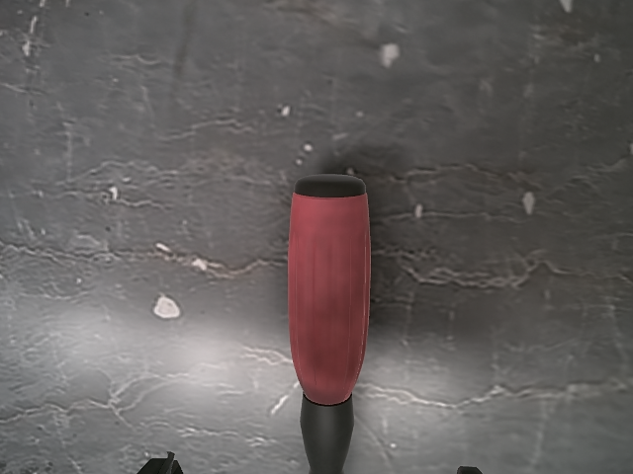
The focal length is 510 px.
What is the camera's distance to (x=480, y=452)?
16.5 cm

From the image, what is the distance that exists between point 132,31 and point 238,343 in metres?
0.094

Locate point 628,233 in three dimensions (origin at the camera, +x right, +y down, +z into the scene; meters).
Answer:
(0.093, -0.001, 0.153)

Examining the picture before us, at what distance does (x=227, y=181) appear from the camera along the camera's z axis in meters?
0.148

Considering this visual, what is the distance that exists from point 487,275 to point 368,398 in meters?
0.053

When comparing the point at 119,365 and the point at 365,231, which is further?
the point at 119,365

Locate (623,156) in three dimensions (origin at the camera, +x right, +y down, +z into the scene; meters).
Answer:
(0.089, -0.023, 0.149)

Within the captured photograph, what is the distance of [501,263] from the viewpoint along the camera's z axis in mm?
154

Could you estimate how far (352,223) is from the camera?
128 mm

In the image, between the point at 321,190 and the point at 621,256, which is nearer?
the point at 321,190

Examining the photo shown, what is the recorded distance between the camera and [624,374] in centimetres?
16.1

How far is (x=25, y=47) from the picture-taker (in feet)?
0.460

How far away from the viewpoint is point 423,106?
145 millimetres

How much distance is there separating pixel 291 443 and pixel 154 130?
10.5cm

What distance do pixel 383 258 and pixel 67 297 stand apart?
9.5cm

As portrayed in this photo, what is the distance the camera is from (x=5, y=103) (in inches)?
5.61

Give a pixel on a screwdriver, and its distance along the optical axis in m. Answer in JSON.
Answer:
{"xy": [315, 271], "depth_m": 0.129}
